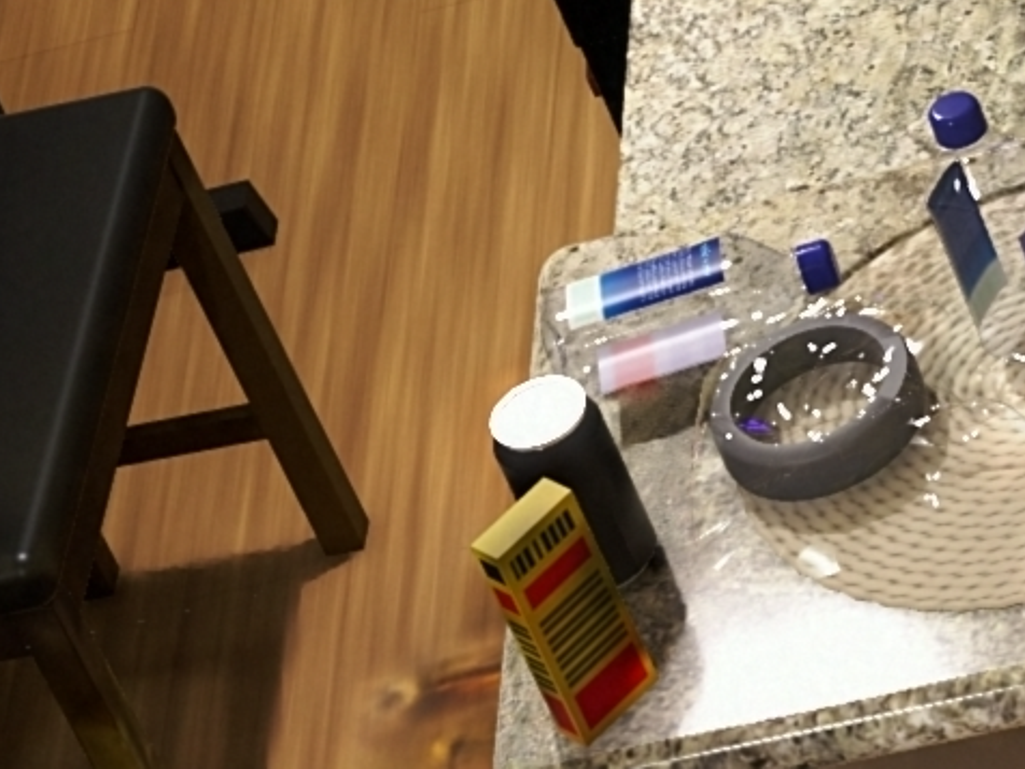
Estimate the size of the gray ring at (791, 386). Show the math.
Actual size ~ 17.0 cm
Edges: (689, 499), (949, 369)
Apparent size = sqrt((949 - 689)**2 + (499 - 369)**2) = 291 px
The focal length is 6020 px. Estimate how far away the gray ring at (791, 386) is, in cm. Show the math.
Distance = focal length * actual size / apparent size = 6020 * 17.0 / 291 = 351.7 cm
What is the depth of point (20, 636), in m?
4.516
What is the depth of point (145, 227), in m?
4.800
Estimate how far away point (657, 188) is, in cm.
396.6
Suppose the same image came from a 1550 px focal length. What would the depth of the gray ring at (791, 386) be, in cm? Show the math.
Distance = focal length * actual size / apparent size = 1550 * 17.0 / 291 = 90.5 cm
